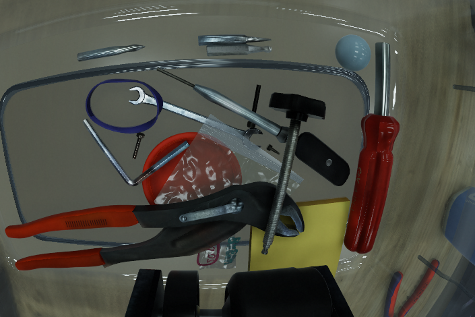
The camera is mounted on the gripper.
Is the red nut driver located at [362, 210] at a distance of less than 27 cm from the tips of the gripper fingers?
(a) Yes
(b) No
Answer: a
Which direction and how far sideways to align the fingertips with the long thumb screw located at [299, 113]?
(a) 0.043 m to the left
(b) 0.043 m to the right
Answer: b
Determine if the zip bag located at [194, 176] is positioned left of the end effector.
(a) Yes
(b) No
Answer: a
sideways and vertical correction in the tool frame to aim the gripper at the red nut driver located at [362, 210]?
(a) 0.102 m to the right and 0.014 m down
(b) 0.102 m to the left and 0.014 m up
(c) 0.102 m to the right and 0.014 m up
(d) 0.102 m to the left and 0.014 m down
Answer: a
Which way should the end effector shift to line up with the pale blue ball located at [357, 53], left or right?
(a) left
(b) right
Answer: b
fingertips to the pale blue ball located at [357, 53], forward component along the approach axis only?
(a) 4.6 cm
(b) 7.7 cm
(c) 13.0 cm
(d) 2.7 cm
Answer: b
